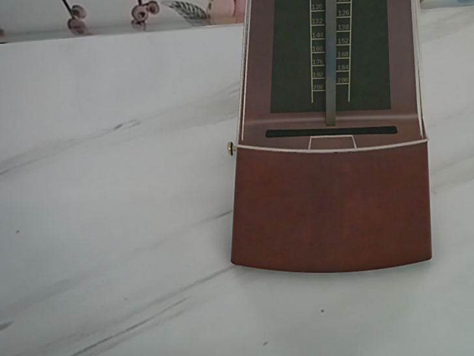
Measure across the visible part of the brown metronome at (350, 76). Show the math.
Real size ≈ 6.5 cm
Opposite edges: (240, 80), (423, 75)
Size in pixels = √((423 - 240)² + (80 - 75)²) = 183 px
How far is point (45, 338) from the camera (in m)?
0.226
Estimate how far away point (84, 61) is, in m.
0.395
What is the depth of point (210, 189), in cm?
28.9
